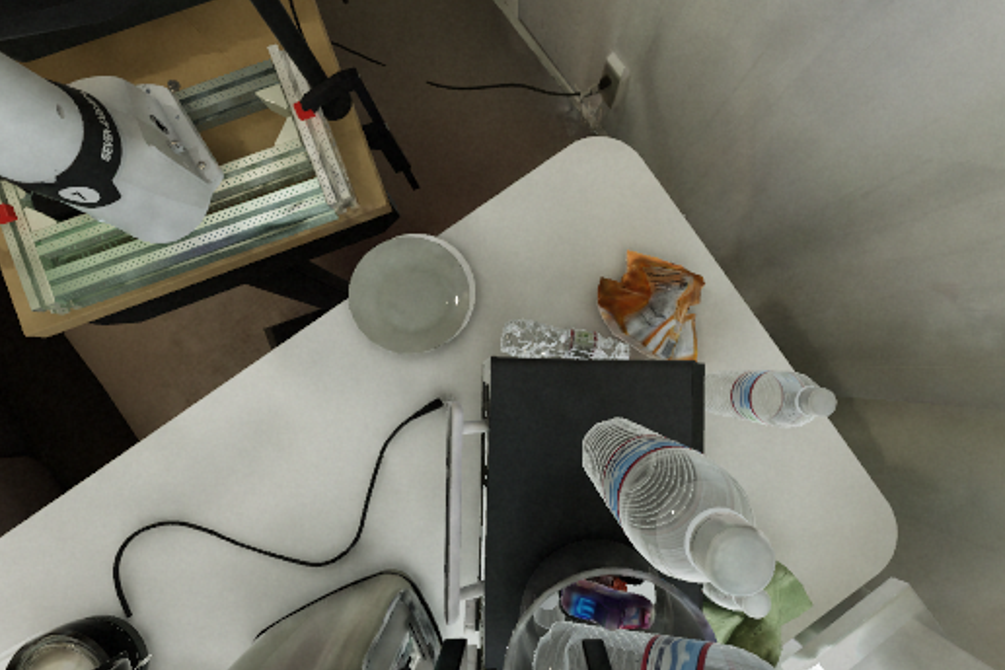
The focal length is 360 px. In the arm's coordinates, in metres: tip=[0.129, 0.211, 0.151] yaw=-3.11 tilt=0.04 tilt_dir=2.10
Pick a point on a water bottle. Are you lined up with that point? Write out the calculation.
Water bottle: at (748, 386)
Going straight down, the gripper lands at: (520, 473)
Error right in the picture ≈ 0.262 m
Error up in the picture ≈ 0.077 m
Picture right, in the arm's axes = (cos(yaw), sin(yaw)) = (cos(-3.11), sin(-3.11)) = (-1.000, -0.032)
Picture up, in the arm's axes = (-sin(yaw), cos(yaw)) = (0.032, -1.000)
Move = error right * picture right + error up * picture up = 0.262 * (-1.000, -0.032) + 0.077 * (0.032, -1.000) = (-0.260, -0.085) m
New position = tip + move = (0.129, 0.211) + (-0.260, -0.085) = (-0.131, 0.126) m
Distance to move = sqrt((-0.260)^2 + (-0.085)^2) = 0.274 m
Lined up (within 0.02 m)? 0.274 >= 0.02, so no
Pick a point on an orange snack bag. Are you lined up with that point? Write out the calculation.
Orange snack bag: at (628, 304)
Going straight down, the gripper lands at: (520, 473)
Error right in the picture ≈ 0.145 m
Error up in the picture ≈ 0.185 m
Picture right, in the arm's axes = (cos(yaw), sin(yaw)) = (cos(-3.11), sin(-3.11)) = (-1.000, -0.032)
Picture up, in the arm's axes = (-sin(yaw), cos(yaw)) = (0.032, -1.000)
Move = error right * picture right + error up * picture up = 0.145 * (-1.000, -0.032) + 0.185 * (0.032, -1.000) = (-0.139, -0.190) m
New position = tip + move = (0.129, 0.211) + (-0.139, -0.190) = (-0.010, 0.021) m
Distance to move = sqrt((-0.139)^2 + (-0.190)^2) = 0.235 m
Lined up (within 0.02 m)? 0.235 >= 0.02, so no
